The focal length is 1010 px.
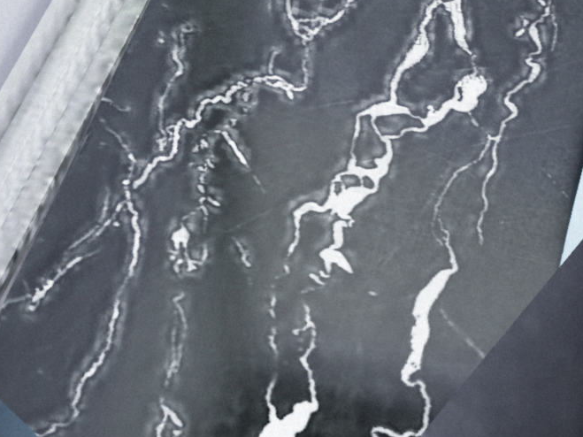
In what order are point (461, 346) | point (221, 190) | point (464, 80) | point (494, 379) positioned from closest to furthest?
point (494, 379)
point (461, 346)
point (221, 190)
point (464, 80)

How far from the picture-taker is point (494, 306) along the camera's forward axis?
36.3 cm

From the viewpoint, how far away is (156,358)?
34.8 cm

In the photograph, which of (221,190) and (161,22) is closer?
(221,190)

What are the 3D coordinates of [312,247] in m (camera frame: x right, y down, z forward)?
(0.008, 0.011, 0.373)

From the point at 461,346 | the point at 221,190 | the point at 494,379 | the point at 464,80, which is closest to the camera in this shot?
the point at 494,379

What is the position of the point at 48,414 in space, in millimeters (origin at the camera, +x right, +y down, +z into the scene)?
(-82, 66, 336)

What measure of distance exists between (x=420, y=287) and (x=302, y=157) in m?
0.071

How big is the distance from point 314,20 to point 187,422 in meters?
0.184

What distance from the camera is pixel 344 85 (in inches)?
16.25

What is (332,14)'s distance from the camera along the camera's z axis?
432 mm

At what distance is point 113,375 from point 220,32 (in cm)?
15.8

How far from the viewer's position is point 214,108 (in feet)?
1.329

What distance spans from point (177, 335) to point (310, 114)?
0.355 ft

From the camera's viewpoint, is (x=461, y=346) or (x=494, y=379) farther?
(x=461, y=346)

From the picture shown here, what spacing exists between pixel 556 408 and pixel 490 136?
1.177 feet

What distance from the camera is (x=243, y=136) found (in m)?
0.398

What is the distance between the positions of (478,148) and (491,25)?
6.4 cm

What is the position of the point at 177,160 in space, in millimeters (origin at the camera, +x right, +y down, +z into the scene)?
(-44, -22, 391)

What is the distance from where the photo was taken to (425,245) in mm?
375

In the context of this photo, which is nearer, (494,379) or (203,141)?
(494,379)

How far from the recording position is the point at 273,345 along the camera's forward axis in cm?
35.2

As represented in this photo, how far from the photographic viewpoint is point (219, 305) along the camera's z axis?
36.0cm
